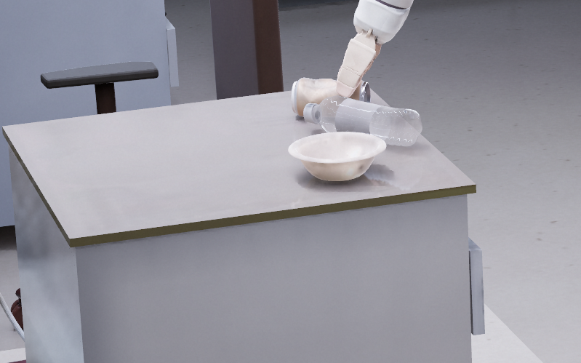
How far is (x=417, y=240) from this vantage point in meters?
4.142

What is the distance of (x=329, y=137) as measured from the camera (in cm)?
425.7

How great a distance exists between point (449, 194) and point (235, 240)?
33.5 cm

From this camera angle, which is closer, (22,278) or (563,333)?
(22,278)

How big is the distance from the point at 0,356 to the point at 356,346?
6.283 feet

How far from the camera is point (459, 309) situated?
4.194 metres

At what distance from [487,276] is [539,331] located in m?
0.368

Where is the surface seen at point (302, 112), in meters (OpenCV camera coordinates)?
(0.019, -0.113, 4.487)

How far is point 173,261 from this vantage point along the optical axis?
4.047m

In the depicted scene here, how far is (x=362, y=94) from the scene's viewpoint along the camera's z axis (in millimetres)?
4459

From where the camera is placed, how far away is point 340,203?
4.088 meters

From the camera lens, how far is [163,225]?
402.9cm

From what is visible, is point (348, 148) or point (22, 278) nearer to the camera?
point (348, 148)

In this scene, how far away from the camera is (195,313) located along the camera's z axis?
13.389 ft

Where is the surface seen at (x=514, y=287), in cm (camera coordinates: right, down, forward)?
(50.5, 23.9, 618.2)

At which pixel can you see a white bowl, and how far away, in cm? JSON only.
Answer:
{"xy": [354, 155], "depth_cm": 424.7}

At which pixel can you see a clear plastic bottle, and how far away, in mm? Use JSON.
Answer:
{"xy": [371, 121], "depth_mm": 4320}

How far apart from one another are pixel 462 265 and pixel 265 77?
1193 mm

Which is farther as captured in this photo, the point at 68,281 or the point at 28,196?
the point at 28,196
